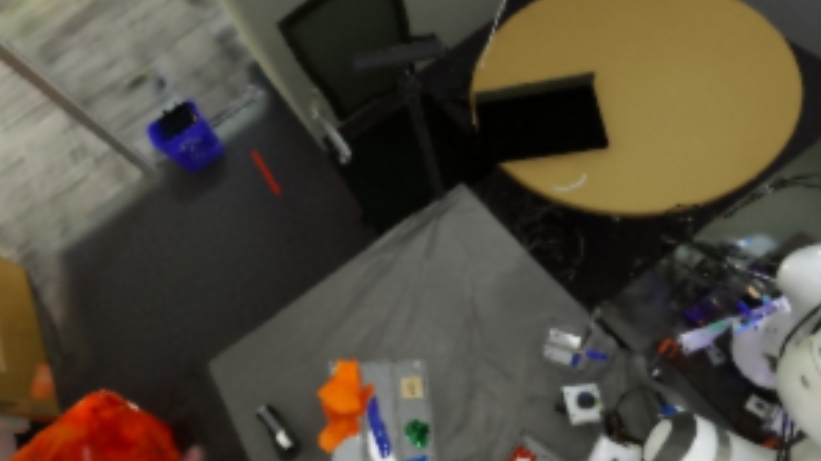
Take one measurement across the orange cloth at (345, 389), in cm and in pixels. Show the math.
Real size ≈ 17.2 cm
Opposite edges: (345, 362), (345, 438)
Size in the image = 438 - 362 = 76 px
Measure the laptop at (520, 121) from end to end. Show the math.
Real size ≈ 35.5 cm
Opposite edges: (478, 129), (599, 109)
Size in the image = √((599 - 478)² + (129 - 109)²) = 123 px
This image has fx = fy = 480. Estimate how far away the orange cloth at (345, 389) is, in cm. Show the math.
Distance = focal length × real size / size in the image = 480 × 17.2 / 76 = 108.6 cm
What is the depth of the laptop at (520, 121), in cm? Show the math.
Distance = focal length × real size / size in the image = 480 × 35.5 / 123 = 138.5 cm
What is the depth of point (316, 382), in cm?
129.8
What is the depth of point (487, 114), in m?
1.522
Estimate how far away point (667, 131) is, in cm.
138.1
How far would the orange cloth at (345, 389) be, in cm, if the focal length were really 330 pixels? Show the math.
Distance = focal length × real size / size in the image = 330 × 17.2 / 76 = 74.7 cm
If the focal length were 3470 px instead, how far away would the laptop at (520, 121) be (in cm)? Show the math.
Distance = focal length × real size / size in the image = 3470 × 35.5 / 123 = 1001.5 cm
